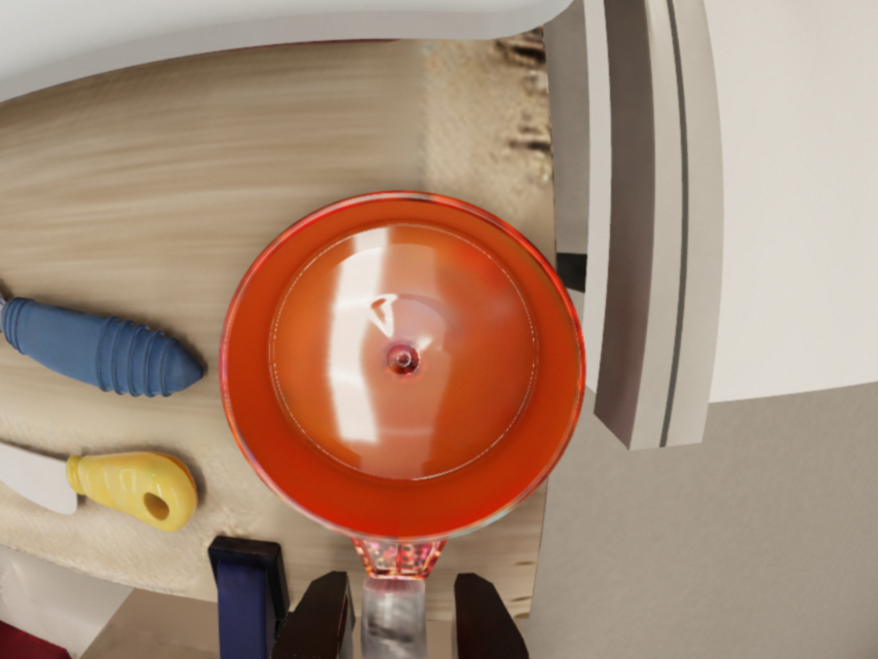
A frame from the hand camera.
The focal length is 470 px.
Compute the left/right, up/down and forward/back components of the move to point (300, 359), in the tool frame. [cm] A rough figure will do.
left 3 centimeters / up 7 centimeters / forward 2 centimeters

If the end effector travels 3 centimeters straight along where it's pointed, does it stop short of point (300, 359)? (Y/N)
N

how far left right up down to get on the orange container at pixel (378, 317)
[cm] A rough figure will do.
left 1 centimeter, then up 9 centimeters

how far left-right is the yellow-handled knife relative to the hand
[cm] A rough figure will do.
left 7 centimeters

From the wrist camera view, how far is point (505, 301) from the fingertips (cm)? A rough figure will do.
approximately 10 centimeters

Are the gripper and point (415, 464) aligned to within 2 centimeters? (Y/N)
N

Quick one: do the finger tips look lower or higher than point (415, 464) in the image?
lower

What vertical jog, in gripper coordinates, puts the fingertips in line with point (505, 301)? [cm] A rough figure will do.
up 9 centimeters

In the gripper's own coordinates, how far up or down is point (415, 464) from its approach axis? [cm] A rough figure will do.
up 4 centimeters

